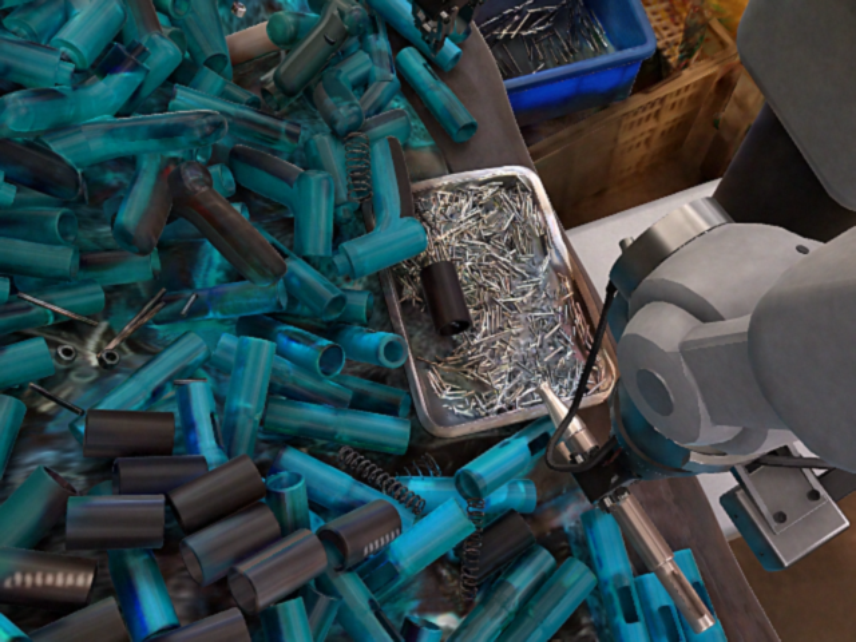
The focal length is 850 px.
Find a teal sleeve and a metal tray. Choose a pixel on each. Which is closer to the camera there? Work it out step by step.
Teal sleeve: pixel (347, 432), depth ≈ 68.4 cm
Metal tray: pixel (581, 290), depth ≈ 77.6 cm
Comparison: 68.4 < 77.6
Closer to the camera: teal sleeve
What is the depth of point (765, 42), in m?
0.629
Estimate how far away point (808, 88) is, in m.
0.601
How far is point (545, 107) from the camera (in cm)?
123.8
